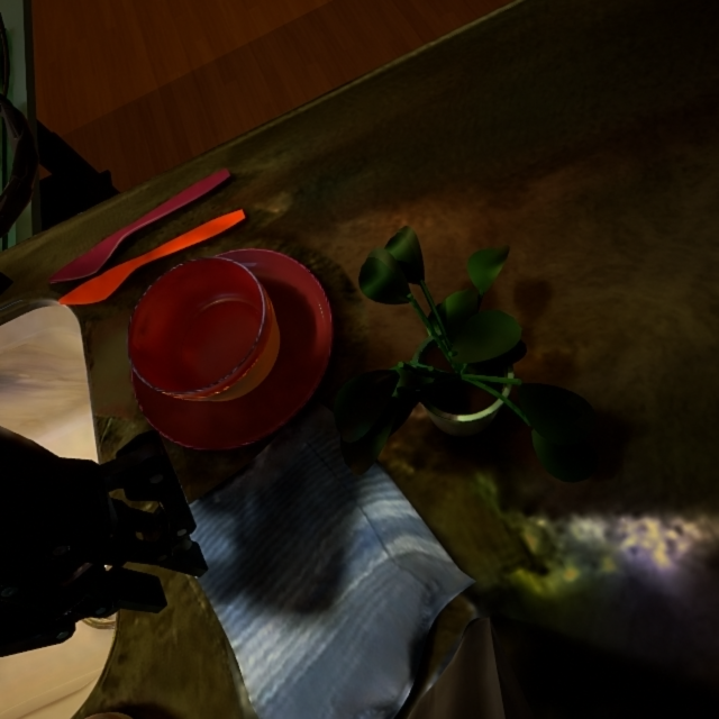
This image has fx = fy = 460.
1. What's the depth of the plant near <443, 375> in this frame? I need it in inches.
10.5 inches
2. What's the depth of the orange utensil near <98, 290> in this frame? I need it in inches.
18.5 inches
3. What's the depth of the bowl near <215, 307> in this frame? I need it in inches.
16.4 inches
